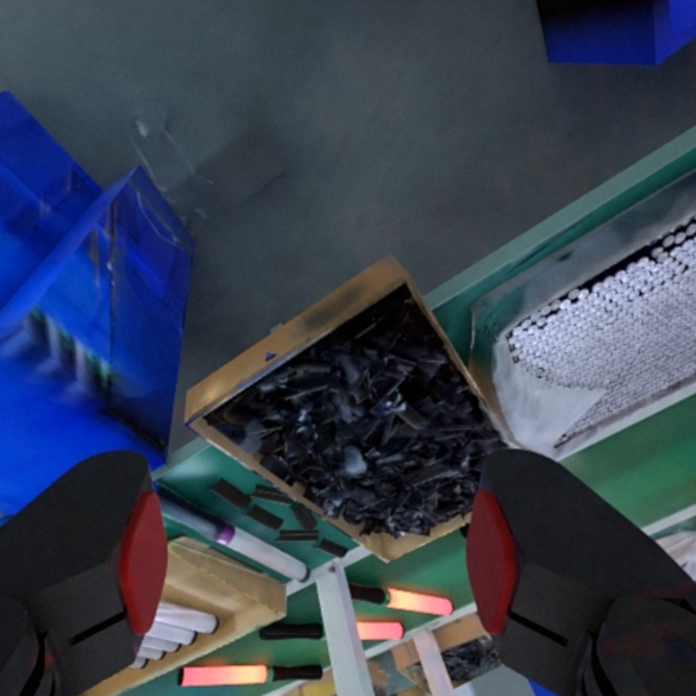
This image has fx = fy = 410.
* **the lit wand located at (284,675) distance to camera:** 88 cm
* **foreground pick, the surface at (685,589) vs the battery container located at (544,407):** The surface at (685,589)
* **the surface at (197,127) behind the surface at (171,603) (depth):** 30 cm
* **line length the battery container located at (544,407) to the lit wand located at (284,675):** 85 cm
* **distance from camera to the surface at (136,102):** 88 cm
